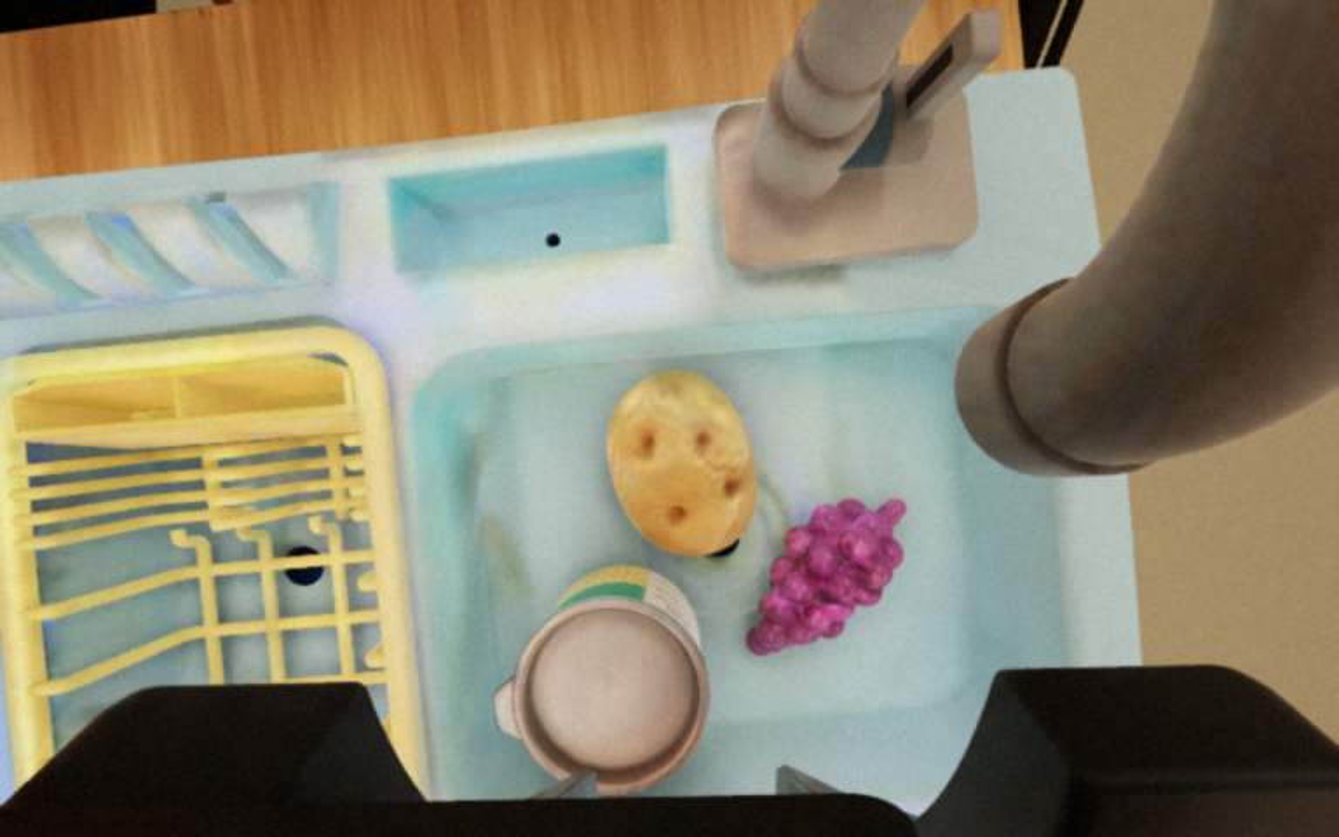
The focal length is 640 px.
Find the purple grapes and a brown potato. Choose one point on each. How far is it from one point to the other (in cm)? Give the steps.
Purple grapes: pixel (829, 578), depth ≈ 22.9 cm
Brown potato: pixel (687, 471), depth ≈ 22.8 cm
Offset across the image ≈ 6.4 cm
Depth offset = 22.9 − 22.8 = 0.1 cm
Straight-line distance = √(offset across the image² + depth offset²) = √(6.4² + 0.1²) = 6.4 cm
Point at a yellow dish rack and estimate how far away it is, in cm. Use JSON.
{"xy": [194, 412], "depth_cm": 20.7}
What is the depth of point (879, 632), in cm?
26.4
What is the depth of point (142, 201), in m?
0.193
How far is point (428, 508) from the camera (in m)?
0.217
